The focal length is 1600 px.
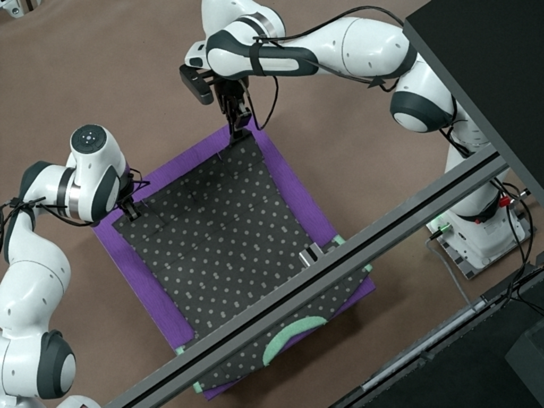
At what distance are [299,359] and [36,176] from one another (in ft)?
2.600

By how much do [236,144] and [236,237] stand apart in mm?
203

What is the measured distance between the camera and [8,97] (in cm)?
368.6

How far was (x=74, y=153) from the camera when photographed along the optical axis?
304.5 cm

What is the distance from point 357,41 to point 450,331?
4.395 ft

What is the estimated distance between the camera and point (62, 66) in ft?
12.169

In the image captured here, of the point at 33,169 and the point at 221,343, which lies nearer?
the point at 221,343

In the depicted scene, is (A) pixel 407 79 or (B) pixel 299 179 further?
(B) pixel 299 179

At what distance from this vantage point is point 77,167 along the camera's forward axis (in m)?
3.041

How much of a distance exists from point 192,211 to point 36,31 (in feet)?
2.063

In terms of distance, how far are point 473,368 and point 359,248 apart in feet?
6.786

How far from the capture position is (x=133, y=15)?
374.8cm

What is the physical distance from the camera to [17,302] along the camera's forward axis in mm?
2798

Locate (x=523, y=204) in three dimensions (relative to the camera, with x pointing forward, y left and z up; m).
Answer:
(3.422, -0.539, -0.001)

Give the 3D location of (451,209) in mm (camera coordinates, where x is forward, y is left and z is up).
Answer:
(3255, -366, -10)

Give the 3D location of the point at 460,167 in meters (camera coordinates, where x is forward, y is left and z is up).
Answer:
(2.313, -0.273, 0.053)

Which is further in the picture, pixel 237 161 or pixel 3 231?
pixel 237 161

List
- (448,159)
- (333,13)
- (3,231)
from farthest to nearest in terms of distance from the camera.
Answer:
(333,13) > (448,159) > (3,231)

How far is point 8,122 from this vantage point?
12.036ft

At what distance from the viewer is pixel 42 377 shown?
9.147 feet

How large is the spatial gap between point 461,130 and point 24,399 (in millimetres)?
967

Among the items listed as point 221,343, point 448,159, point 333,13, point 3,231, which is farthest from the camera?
point 333,13

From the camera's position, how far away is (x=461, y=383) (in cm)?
425.9
